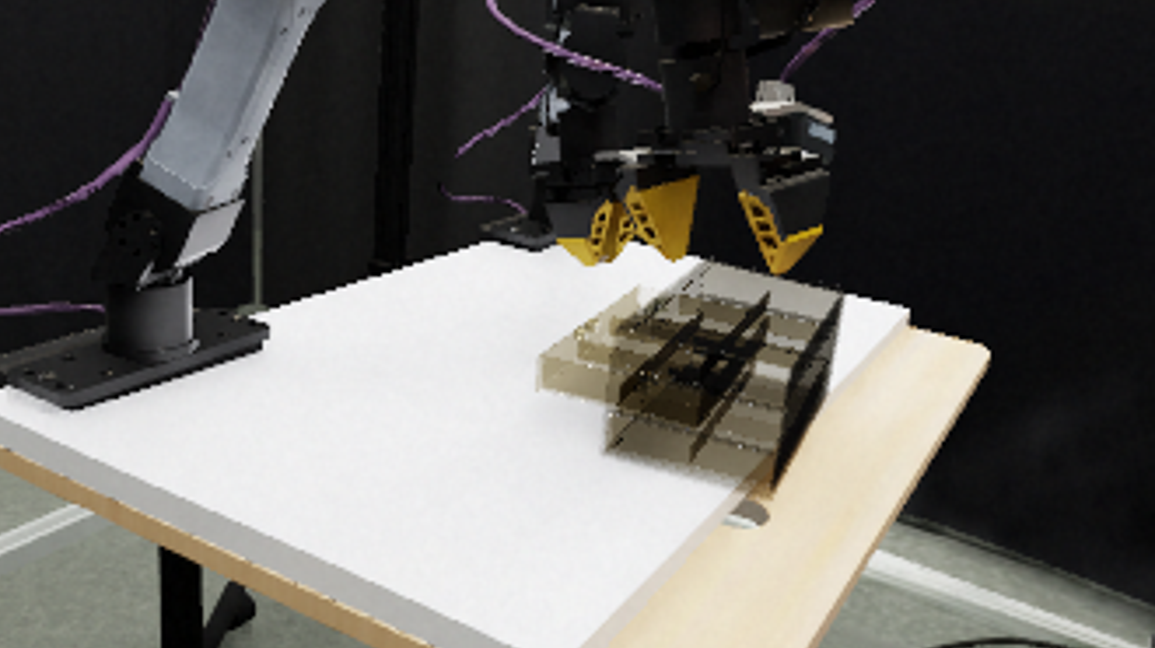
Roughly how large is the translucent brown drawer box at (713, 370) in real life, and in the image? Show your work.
True size ≈ 22.2 cm
Edge pixels: (567, 334), (825, 398)
Apparent size = √((825 − 567)² + (398 − 334)²) = 266 px
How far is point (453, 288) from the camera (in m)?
1.13
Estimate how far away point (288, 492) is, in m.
0.69
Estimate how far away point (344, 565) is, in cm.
61.4
